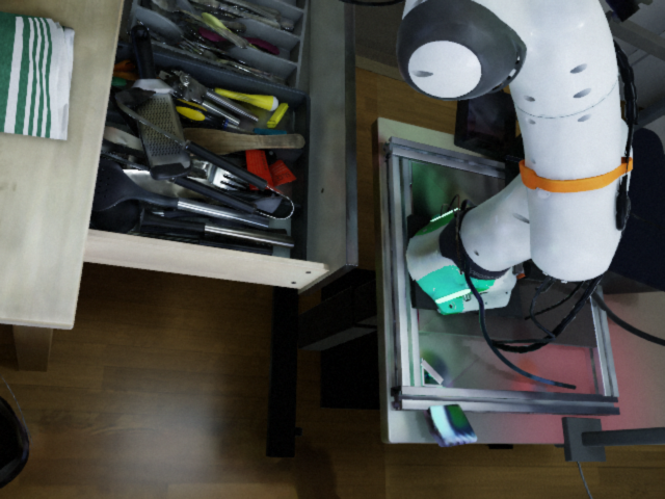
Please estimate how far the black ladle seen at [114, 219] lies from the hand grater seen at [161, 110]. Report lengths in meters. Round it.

Approximately 0.2 m

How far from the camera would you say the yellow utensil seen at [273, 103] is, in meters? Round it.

Approximately 1.1 m

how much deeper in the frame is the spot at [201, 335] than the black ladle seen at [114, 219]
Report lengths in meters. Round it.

Approximately 0.8 m

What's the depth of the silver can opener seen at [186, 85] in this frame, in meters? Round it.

Approximately 1.0 m

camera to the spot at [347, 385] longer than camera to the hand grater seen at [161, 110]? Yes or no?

Yes

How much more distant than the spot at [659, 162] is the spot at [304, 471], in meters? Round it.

Approximately 0.4 m

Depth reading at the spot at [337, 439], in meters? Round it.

Approximately 1.7 m

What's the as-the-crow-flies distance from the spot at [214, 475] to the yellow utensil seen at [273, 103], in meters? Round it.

Approximately 1.0 m

